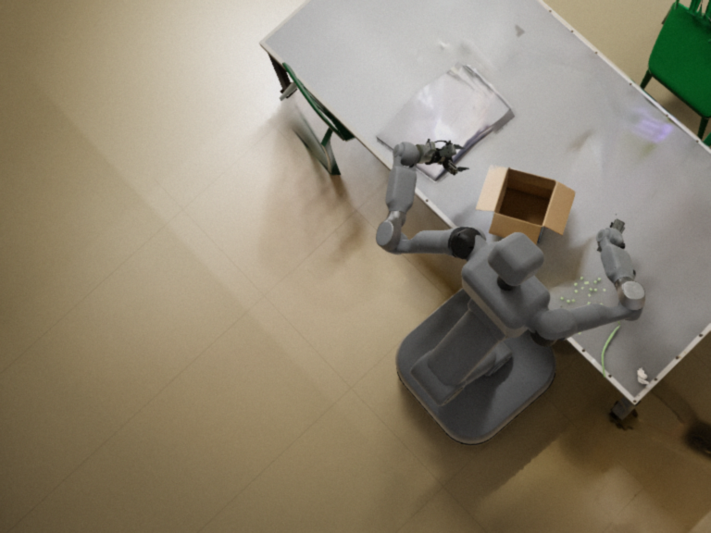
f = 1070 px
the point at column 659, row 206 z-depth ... 4.48 meters
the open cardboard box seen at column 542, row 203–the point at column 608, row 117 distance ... 0.48 meters
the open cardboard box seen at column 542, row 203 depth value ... 4.53 meters
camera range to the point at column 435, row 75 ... 4.75 meters
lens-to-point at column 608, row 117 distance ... 4.61 meters
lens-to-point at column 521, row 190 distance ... 4.54 meters
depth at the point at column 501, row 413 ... 4.61 meters
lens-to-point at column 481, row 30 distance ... 4.78 meters
